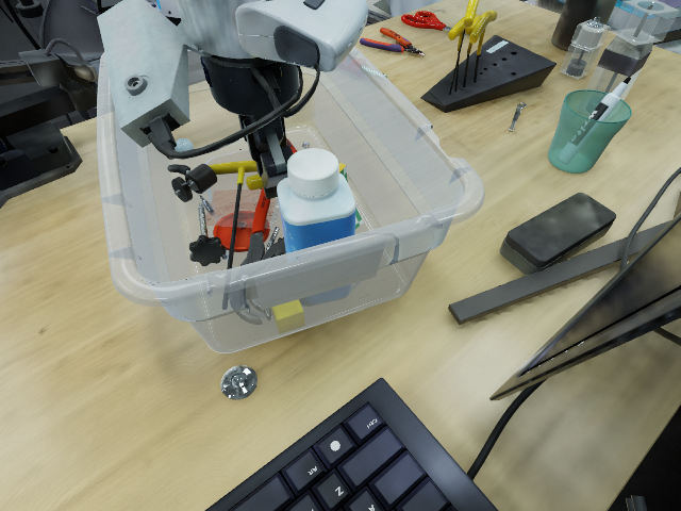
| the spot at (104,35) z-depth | 307 millimeters |
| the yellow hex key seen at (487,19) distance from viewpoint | 579 millimeters |
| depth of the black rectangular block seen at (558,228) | 443 millimeters |
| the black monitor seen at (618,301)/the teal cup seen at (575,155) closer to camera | the black monitor |
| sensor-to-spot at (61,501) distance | 304 millimeters |
